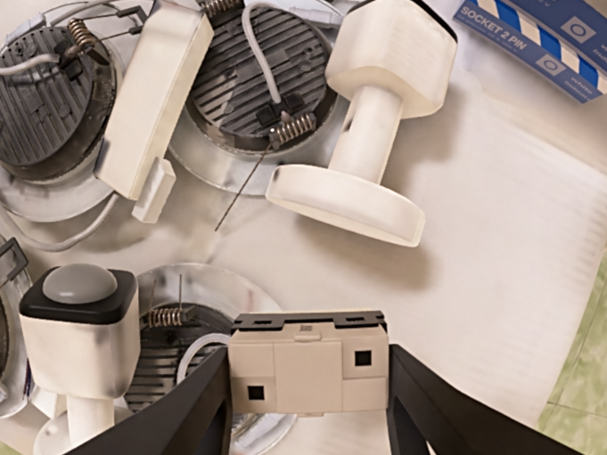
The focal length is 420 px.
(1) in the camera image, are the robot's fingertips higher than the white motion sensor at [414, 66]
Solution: No.
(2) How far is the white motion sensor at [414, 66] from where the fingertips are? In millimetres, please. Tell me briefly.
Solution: 121 mm from the fingertips.
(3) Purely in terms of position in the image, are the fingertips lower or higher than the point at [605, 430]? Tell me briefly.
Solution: The fingertips are higher in the image.
